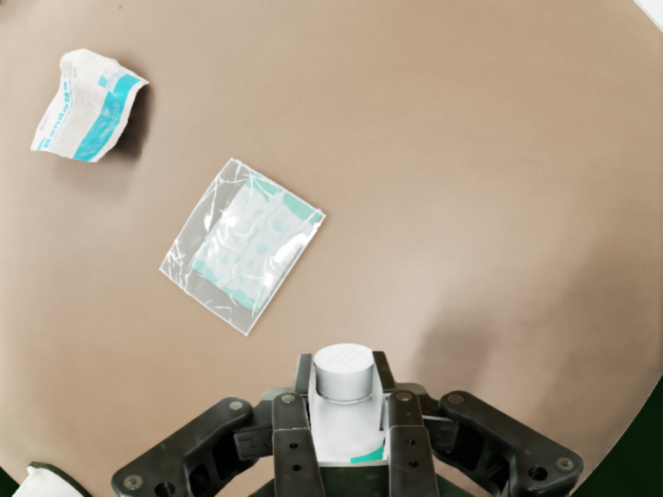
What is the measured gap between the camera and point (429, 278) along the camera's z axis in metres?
0.242

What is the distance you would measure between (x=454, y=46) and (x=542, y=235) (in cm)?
16.7

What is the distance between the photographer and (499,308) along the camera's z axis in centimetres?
24.4

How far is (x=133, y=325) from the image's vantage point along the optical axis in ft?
0.845

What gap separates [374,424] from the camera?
143 millimetres

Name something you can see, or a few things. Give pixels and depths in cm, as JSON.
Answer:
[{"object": "gauze", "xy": [249, 238], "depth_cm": 23.2}]

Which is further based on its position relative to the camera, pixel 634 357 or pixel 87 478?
pixel 87 478

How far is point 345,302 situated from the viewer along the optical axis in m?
0.247

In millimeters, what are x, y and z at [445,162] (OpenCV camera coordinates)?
(83, -63, 227)

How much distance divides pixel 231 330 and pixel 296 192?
12.2cm

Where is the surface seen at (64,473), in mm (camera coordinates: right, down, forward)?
(-418, 352, 309)

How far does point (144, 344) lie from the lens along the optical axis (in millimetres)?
260

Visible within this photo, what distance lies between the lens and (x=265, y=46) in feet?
0.709

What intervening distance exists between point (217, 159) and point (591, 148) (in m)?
0.315

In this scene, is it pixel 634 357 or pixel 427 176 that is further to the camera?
pixel 634 357

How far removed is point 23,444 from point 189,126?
1.966 feet

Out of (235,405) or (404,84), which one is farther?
(404,84)

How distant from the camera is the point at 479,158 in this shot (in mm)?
226
